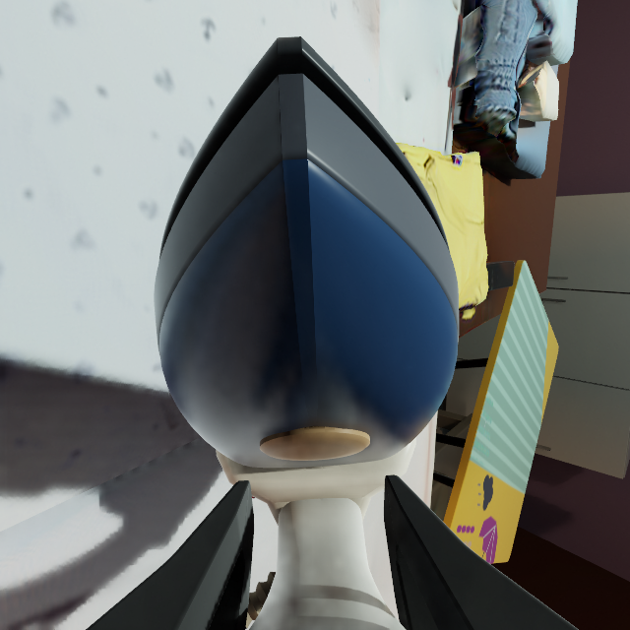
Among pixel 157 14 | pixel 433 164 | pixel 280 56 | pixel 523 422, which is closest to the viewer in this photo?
pixel 280 56

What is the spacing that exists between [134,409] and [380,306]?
0.165 metres

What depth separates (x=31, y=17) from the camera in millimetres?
150

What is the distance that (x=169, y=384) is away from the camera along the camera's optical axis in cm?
10.3

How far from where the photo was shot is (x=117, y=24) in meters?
0.172

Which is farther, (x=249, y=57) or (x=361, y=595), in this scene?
(x=249, y=57)

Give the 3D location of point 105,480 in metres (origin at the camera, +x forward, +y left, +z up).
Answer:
(0.190, 0.093, -0.074)

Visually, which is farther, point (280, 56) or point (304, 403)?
point (304, 403)

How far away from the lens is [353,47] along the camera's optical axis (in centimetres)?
28.6

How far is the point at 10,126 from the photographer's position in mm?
149

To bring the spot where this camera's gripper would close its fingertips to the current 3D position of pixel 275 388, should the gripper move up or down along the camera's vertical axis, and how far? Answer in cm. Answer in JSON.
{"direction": "up", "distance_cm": 3.1}

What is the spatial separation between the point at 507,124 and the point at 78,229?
0.415m

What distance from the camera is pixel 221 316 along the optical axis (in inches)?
2.73

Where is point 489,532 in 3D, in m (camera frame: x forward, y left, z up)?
(0.695, -0.285, -0.355)

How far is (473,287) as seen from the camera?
46.4cm

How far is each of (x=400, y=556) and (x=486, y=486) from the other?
0.647 meters

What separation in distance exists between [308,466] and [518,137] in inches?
19.50

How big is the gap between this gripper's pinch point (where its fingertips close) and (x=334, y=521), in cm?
6.1

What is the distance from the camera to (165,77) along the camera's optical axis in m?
0.190

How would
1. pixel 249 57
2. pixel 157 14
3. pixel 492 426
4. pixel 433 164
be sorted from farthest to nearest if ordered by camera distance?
pixel 492 426 > pixel 433 164 > pixel 249 57 > pixel 157 14

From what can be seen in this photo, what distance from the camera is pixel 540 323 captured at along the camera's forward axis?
2.607 feet

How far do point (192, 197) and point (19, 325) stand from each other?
0.130 m

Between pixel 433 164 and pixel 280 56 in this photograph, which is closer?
pixel 280 56

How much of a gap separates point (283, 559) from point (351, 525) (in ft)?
0.103

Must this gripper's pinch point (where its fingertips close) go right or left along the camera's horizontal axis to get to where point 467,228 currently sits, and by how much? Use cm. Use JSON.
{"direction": "right", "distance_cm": 15.6}

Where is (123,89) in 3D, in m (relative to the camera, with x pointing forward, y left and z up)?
(0.177, 0.080, 0.094)

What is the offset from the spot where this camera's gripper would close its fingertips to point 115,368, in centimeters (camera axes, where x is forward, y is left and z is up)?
(8.3, 8.9, 2.1)
